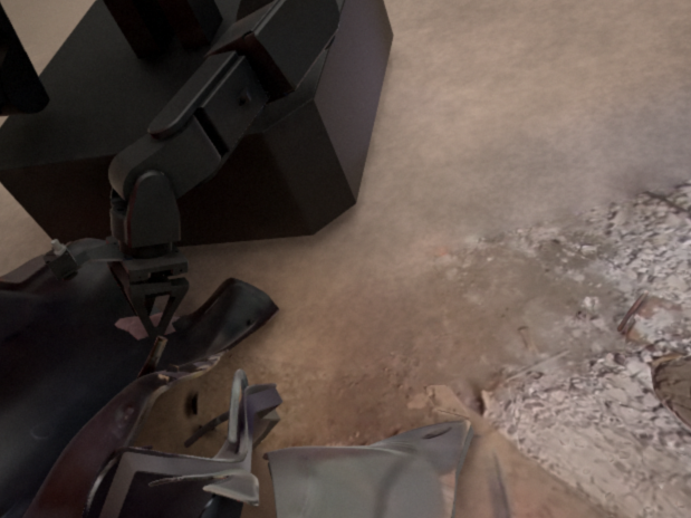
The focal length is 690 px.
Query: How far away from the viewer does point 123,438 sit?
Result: About 61.4 centimetres from the camera.
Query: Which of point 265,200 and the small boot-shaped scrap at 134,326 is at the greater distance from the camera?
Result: It's point 265,200.
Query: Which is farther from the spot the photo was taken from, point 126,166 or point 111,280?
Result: The farther one is point 111,280.
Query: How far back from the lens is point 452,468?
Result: 72.5 centimetres or so.
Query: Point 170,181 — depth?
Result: Roughly 72.7 centimetres.
